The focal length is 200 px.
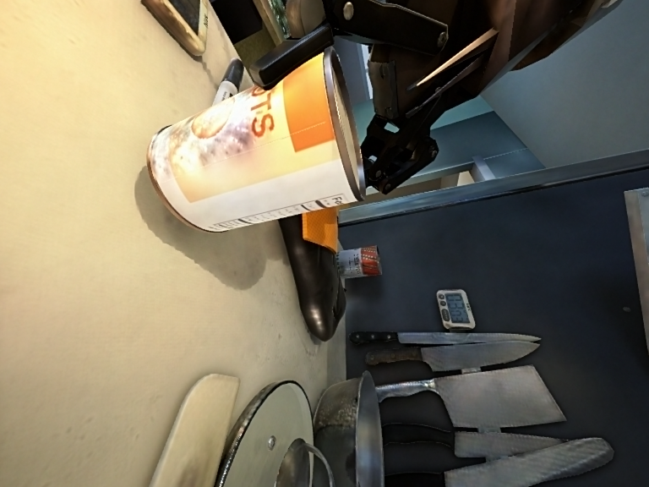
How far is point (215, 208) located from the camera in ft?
0.383

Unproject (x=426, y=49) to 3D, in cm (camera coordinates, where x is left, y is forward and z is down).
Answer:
(-5.3, 10.7, -10.1)

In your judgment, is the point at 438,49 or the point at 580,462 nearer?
the point at 438,49

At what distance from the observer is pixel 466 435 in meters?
0.354

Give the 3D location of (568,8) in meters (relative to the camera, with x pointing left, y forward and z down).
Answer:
(-0.128, 0.108, -0.123)

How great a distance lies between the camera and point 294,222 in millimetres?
279

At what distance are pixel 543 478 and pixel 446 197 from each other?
2.049ft

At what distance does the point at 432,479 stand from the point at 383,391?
131mm

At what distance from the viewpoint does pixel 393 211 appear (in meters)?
0.714

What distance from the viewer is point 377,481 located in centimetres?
32.8

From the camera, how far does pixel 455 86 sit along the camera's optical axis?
0.454ft

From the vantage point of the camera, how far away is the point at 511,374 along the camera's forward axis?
1.227ft

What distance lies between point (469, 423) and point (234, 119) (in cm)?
54.6

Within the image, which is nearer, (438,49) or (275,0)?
(438,49)

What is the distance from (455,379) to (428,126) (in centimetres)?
46.2

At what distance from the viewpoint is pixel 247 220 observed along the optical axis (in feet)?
0.421

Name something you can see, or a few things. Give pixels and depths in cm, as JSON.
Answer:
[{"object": "spatula", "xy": [195, 436], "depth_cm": 13.7}, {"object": "can", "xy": [209, 189], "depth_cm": 10.8}, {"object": "glass pot lid", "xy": [275, 435], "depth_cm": 18.5}]

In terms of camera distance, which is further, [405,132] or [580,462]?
[580,462]
